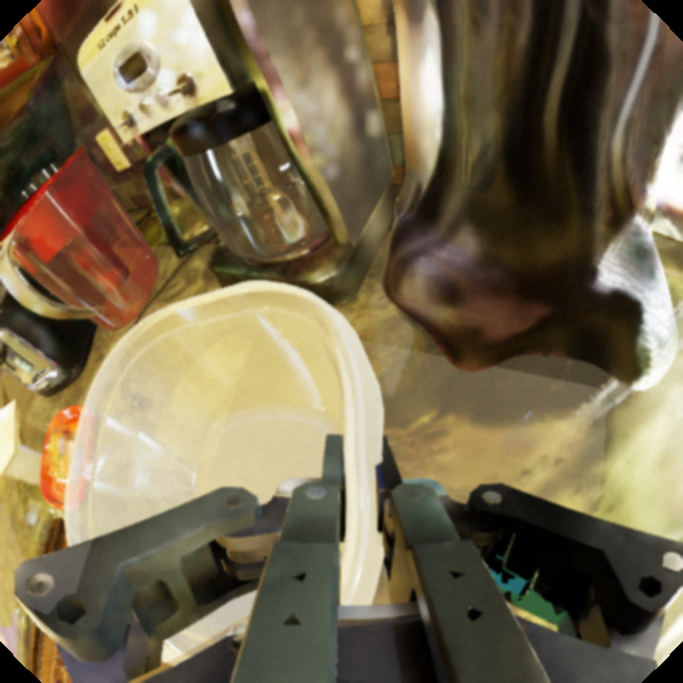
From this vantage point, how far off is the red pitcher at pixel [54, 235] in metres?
0.250 metres
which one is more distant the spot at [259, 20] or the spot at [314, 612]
the spot at [259, 20]
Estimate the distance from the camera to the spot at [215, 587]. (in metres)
0.055 metres
